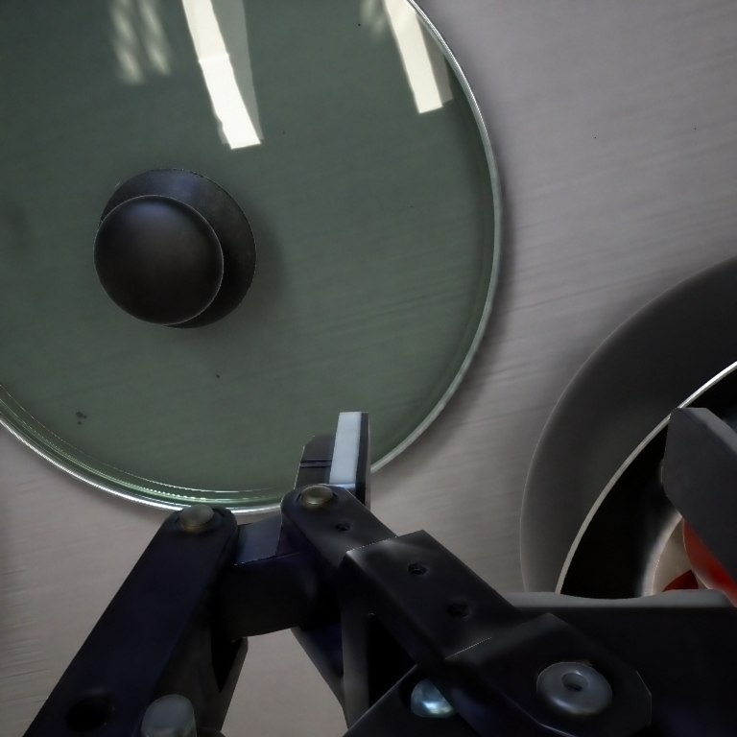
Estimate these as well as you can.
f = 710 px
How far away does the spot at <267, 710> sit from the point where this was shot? Close to 14.9 inches.
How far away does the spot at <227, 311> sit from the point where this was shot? Close to 10.7 inches.
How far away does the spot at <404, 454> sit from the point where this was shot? Close to 12.8 inches.
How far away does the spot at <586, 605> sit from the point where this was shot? Close to 3.7 inches.
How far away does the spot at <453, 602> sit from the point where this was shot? Close to 3.3 inches.
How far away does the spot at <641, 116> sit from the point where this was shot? Close to 10.7 inches.
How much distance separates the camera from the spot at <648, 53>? Roughly 10.4 inches.
